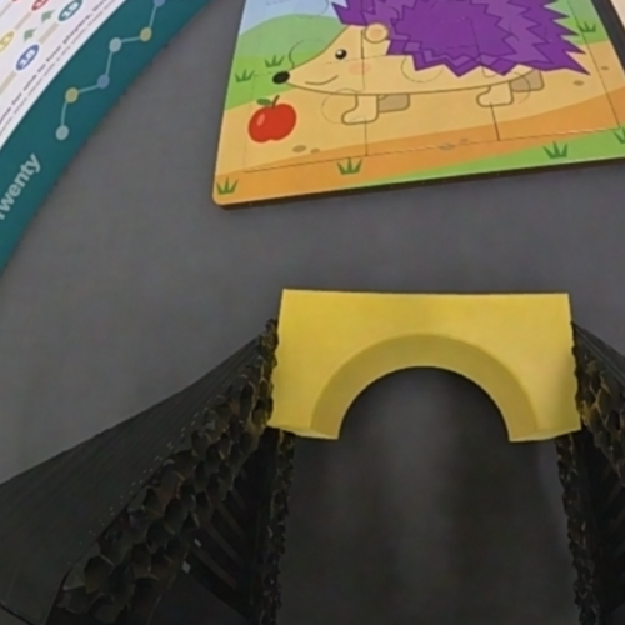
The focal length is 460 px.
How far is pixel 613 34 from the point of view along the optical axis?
0.401ft

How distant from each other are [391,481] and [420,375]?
0.030m

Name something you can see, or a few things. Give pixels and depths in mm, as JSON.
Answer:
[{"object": "yellow arch block", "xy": [525, 344], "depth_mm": 81}]

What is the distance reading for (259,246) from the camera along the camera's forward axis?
0.468 feet

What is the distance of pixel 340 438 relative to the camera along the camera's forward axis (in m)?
0.124

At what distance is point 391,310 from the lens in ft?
0.291

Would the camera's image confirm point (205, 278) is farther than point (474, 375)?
Yes

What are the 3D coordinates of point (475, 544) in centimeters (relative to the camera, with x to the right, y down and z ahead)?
(3.8, 6.4, 10.9)

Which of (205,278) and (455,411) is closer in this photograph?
(455,411)

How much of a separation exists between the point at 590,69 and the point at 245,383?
0.466 ft

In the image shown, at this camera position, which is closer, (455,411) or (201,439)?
(201,439)

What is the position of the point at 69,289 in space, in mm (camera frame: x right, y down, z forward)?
(-93, -3, 162)

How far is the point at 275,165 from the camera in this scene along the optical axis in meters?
0.141

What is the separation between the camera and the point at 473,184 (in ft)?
0.418

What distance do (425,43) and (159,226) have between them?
0.371 ft

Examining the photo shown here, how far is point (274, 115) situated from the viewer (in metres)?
0.145

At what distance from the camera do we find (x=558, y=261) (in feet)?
0.380

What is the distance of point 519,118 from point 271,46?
0.096 metres
